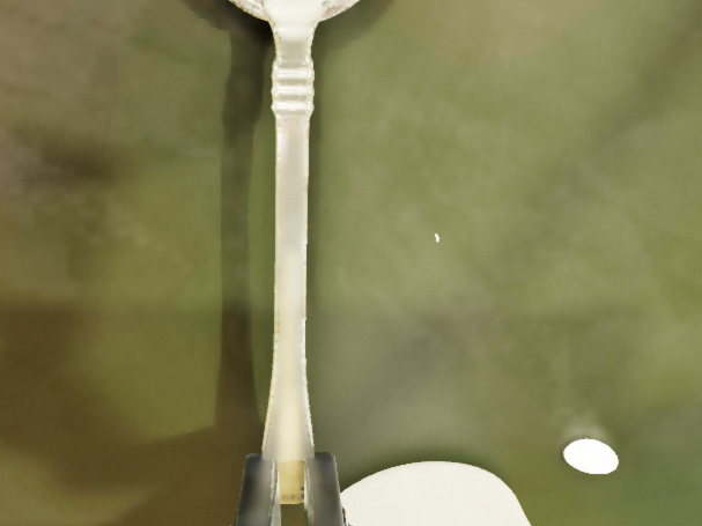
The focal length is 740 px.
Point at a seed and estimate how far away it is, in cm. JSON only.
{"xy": [585, 460], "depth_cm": 20.2}
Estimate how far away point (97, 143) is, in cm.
13.4
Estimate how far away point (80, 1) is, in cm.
11.8
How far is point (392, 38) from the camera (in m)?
0.13
